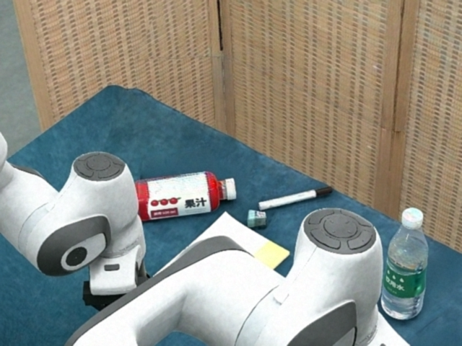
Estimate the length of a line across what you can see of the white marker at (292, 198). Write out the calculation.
Actual size ~ 10.9 cm
Edge pixels: (259, 206), (315, 193)
Size in the image = sqrt((315 - 259)**2 + (206 - 193)**2) = 57 px
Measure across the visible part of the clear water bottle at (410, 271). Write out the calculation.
Actual size ~ 6.3 cm
Edge pixels: (385, 270), (425, 273)
Size in the image = sqrt((425 - 385)**2 + (273 - 270)**2) = 40 px
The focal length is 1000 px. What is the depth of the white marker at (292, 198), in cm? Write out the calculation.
Distance from the camera = focal length * actual size / size in the image = 1000 * 10.9 / 57 = 191.2 cm
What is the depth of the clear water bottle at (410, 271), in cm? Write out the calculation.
Distance from the camera = focal length * actual size / size in the image = 1000 * 6.3 / 40 = 157.5 cm
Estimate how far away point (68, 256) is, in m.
1.32
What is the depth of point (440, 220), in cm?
227.8
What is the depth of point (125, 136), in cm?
201.1
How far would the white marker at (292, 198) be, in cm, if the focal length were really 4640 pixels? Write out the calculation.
Distance from the camera = focal length * actual size / size in the image = 4640 * 10.9 / 57 = 887.3 cm
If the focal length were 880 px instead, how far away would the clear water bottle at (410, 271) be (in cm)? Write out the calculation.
Distance from the camera = focal length * actual size / size in the image = 880 * 6.3 / 40 = 138.6 cm
